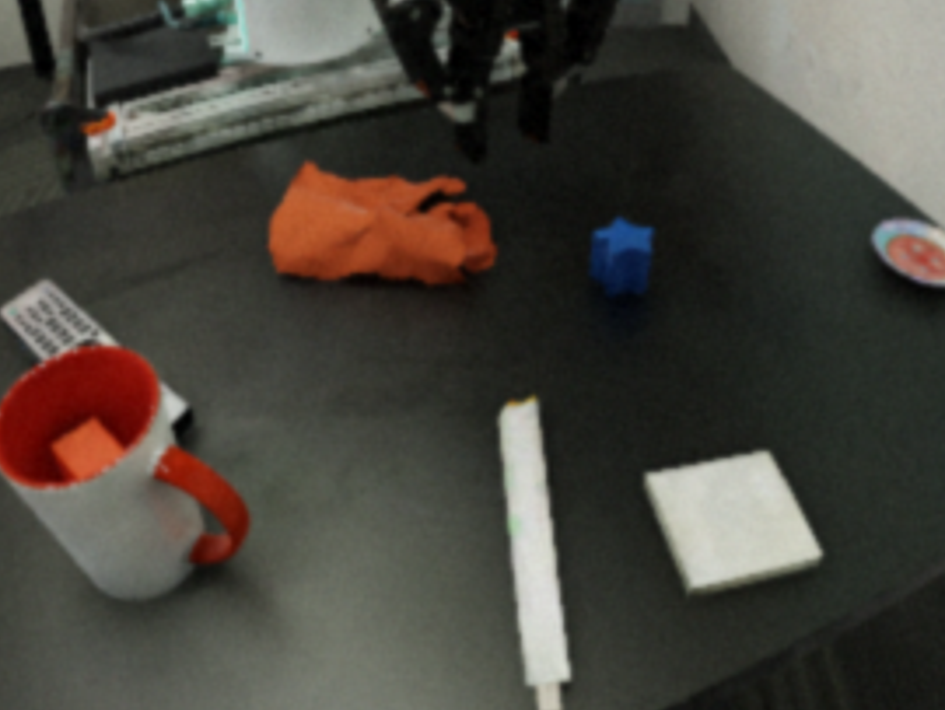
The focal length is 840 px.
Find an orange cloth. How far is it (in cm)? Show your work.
Position in the image: (309, 225)
Edges: (273, 215), (489, 240)
Span in pixels = sqrt((489 - 273)^2 + (240 - 215)^2) = 217 px
True span ≈ 16.4 cm
Distance = focal length * true span / span in pixels = 840 * 16.4 / 217 = 63.5 cm
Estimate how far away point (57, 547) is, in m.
0.399
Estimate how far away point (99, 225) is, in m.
0.615
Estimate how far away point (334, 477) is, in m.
0.459
